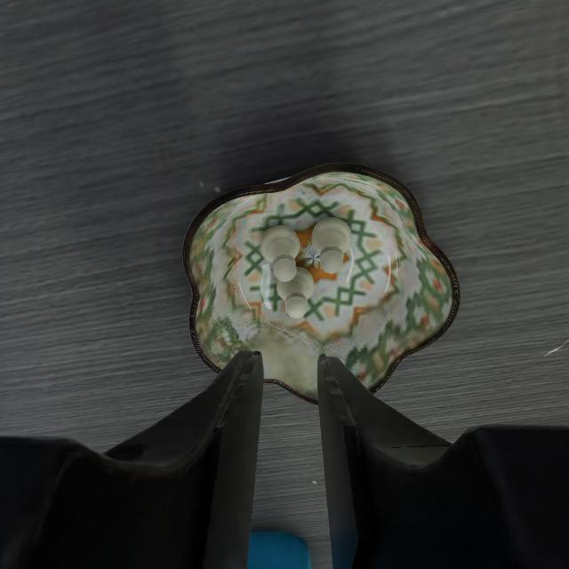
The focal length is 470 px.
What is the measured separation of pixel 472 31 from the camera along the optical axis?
0.158 metres

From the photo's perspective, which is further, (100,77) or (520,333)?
(520,333)

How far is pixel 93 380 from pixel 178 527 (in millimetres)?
203

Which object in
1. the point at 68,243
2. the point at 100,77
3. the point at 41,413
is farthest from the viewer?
the point at 41,413

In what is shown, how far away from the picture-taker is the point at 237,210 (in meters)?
0.173

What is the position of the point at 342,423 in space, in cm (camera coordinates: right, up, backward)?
(1.1, -2.6, -8.8)

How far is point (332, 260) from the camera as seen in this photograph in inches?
6.61

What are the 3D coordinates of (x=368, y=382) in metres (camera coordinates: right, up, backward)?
(0.034, -0.040, -0.192)

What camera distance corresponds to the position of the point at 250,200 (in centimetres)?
17.1

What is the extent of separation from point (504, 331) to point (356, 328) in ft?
0.241

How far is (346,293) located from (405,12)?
0.106m

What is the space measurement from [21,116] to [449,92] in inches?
6.19

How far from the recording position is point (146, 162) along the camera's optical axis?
184 mm

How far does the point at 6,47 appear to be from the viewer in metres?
0.164

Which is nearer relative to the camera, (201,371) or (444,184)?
(444,184)

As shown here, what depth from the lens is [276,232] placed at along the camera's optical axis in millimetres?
182

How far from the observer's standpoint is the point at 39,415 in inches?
10.22
